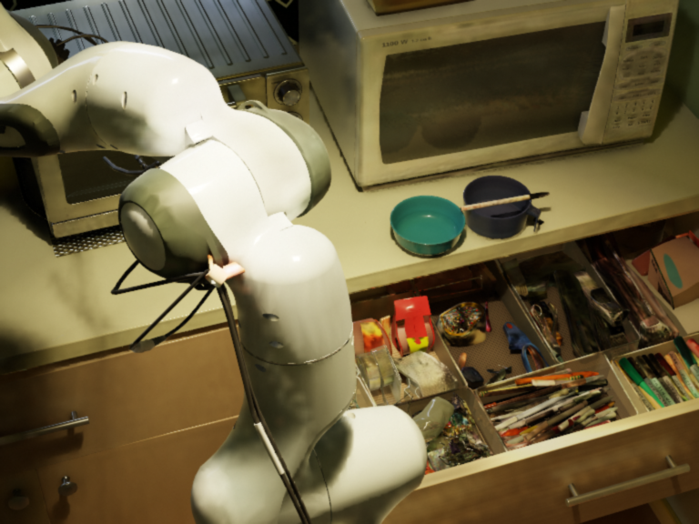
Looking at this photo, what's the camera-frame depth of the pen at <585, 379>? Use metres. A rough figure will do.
approx. 1.9m

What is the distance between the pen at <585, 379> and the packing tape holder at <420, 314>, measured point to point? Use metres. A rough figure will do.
approx. 0.3m

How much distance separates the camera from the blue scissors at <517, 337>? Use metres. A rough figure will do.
approx. 2.0m

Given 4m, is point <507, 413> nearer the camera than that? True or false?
true

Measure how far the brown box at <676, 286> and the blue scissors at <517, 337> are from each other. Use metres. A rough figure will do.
approx. 0.3m

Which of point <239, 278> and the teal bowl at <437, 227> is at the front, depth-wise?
point <239, 278>

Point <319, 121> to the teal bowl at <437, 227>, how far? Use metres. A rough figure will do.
approx. 0.3m

